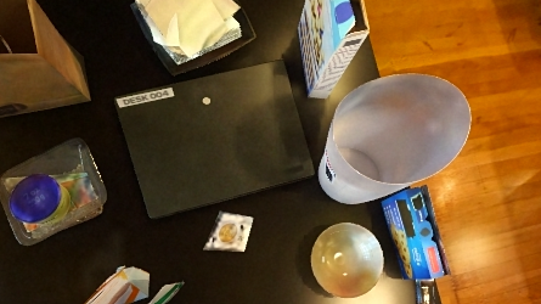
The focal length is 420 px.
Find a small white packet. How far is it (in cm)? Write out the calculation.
Pixel: (234, 237)
Edge pixels: (223, 250), (233, 214)
Span in pixels = √((233 − 223)² + (250 − 214)²) = 37 px
Physical span ≈ 8.4 cm
Depth = focal length × physical span / span in pixels = 420 × 8.4 / 37 = 95.4 cm
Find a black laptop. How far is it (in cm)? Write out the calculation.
Pixel: (258, 108)
Edge pixels: (131, 159), (298, 114)
Span in pixels = √((298 − 131)² + (159 − 114)²) = 173 px
Physical span ≈ 38.8 cm
Depth = focal length × physical span / span in pixels = 420 × 38.8 / 173 = 94.2 cm
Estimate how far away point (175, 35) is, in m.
0.911
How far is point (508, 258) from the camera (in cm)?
191.7
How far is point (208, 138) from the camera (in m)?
0.952
